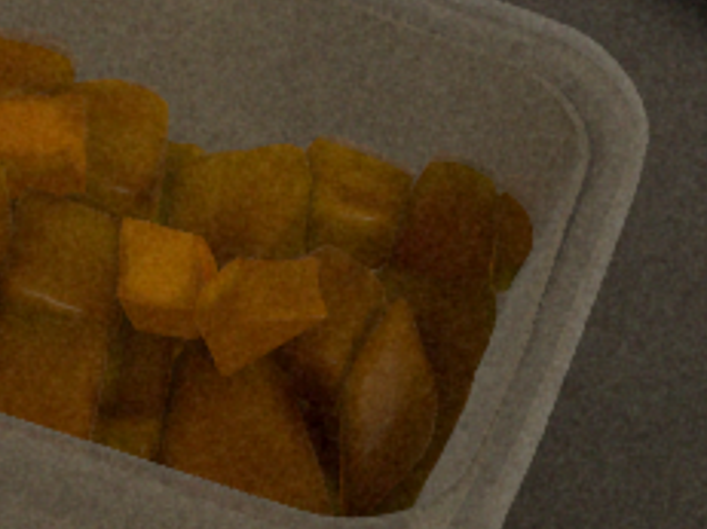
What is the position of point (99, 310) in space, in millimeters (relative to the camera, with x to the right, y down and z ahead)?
(-46, 8, 406)

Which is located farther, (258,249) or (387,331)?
(258,249)

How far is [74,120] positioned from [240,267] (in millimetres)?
46

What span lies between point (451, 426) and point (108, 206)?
0.267ft

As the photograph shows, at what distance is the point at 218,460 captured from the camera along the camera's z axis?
396 millimetres

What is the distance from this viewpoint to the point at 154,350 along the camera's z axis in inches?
16.43

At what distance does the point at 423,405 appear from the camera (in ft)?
1.314

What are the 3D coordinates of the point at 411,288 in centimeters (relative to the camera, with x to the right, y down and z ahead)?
(1.1, 0.5, 43.0)

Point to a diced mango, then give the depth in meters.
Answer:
(469, 200), 0.436 meters

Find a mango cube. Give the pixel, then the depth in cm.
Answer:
[267, 288], 40.5 cm

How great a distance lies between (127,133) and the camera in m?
0.446

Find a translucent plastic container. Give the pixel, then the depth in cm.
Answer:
(423, 71), 42.9 cm

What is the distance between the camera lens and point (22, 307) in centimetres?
40.4

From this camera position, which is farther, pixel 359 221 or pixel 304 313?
pixel 359 221

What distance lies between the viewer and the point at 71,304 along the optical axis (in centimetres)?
40.4

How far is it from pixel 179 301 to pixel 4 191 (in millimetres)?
38

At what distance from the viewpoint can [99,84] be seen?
1.492 feet

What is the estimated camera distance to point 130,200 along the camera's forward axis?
43.8cm
